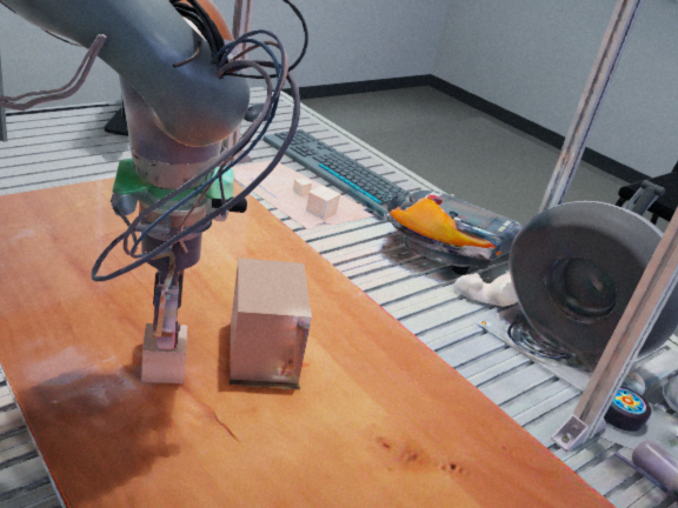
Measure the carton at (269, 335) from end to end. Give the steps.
True span ≈ 18.6 cm
Endpoints: (265, 387), (275, 261)
Span in pixels = √((275 − 265)² + (387 − 261)²) = 126 px
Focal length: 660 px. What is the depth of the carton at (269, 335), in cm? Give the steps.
Distance from the camera = focal length × true span ÷ span in pixels = 660 × 18.6 ÷ 126 = 97.4 cm
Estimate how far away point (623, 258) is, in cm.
97.9
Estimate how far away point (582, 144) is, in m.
1.26
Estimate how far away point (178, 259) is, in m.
0.81
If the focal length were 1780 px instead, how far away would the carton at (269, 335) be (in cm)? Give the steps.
Distance from the camera = focal length × true span ÷ span in pixels = 1780 × 18.6 ÷ 126 = 262.8 cm
